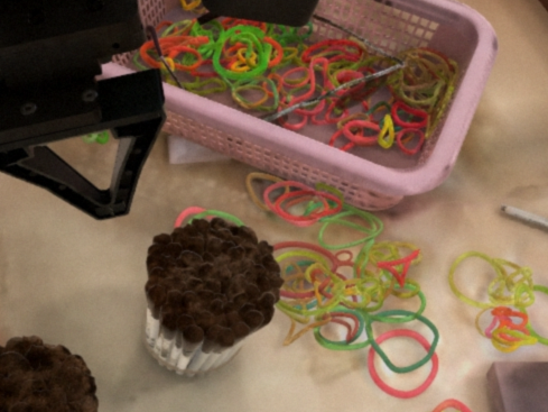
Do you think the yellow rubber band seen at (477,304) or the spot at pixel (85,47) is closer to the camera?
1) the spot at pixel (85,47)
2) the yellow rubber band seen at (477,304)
1
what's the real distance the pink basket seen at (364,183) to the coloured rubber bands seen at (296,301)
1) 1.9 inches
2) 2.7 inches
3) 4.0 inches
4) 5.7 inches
2
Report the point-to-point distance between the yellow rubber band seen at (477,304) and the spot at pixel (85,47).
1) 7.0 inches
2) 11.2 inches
2
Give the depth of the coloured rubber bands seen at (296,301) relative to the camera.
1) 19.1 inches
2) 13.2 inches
1
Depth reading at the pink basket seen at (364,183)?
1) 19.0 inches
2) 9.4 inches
1
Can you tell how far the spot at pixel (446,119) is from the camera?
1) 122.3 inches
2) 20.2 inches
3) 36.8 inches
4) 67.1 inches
2
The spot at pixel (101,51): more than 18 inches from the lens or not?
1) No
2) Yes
1
